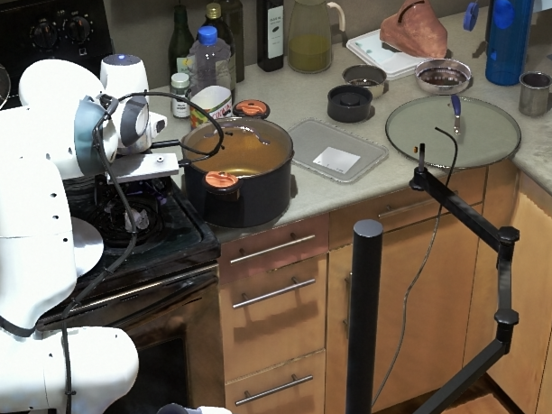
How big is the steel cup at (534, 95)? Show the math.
True size ≈ 10.6 cm
Opposite edges: (534, 116), (536, 71)
Size in the image = √((536 − 534)² + (116 − 71)²) = 45 px
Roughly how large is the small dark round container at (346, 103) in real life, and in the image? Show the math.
True size ≈ 10.0 cm
Opposite edges: (327, 104), (370, 104)
Size in the image = 370 − 327 = 43 px
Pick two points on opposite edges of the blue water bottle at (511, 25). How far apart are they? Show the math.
True size ≈ 9.1 cm
Opposite edges: (491, 23), (530, 28)
Size in the image = √((530 − 491)² + (28 − 23)²) = 39 px
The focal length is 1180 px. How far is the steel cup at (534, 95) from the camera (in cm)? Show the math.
Distance = focal length × true size / size in the image = 1180 × 10.6 / 45 = 278.0 cm
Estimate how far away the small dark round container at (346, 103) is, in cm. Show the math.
Distance = focal length × true size / size in the image = 1180 × 10.0 / 43 = 274.4 cm
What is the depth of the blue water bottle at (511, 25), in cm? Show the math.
Distance = focal length × true size / size in the image = 1180 × 9.1 / 39 = 275.3 cm
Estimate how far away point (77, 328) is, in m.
1.67
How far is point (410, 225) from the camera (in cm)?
270.3
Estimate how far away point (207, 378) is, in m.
2.51
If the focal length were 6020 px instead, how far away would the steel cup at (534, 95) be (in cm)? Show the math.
Distance = focal length × true size / size in the image = 6020 × 10.6 / 45 = 1418.0 cm
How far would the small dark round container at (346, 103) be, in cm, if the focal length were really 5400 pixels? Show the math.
Distance = focal length × true size / size in the image = 5400 × 10.0 / 43 = 1255.8 cm
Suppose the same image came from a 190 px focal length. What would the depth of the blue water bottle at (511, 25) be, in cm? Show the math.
Distance = focal length × true size / size in the image = 190 × 9.1 / 39 = 44.3 cm
